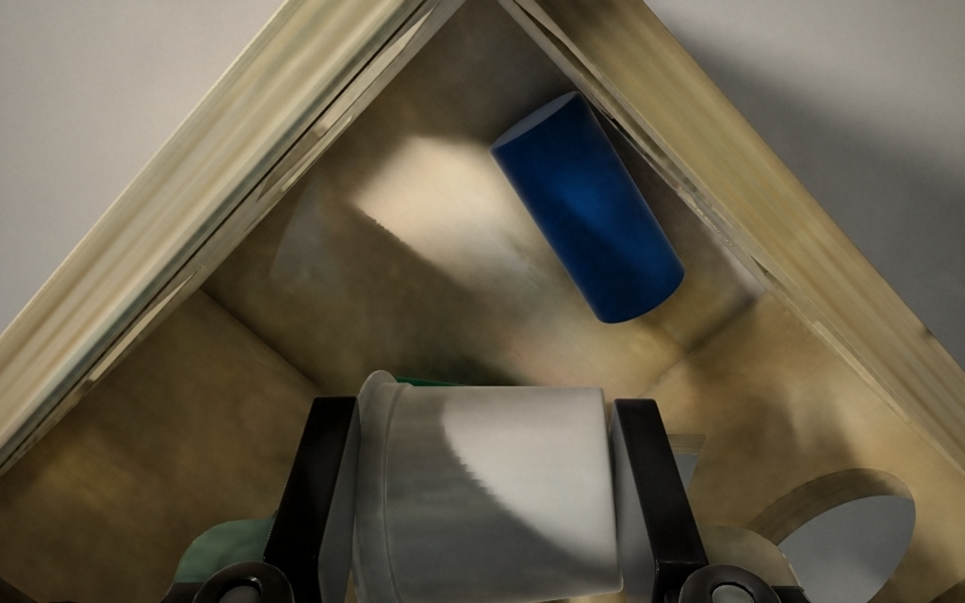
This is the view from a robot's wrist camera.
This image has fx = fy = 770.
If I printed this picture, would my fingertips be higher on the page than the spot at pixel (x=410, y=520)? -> yes
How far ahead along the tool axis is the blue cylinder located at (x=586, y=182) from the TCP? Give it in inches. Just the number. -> 3.0
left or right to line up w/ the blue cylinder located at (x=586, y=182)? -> right
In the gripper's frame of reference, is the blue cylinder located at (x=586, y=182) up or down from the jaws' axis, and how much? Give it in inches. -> 0.8 up
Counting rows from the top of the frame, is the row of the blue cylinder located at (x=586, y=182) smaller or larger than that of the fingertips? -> smaller
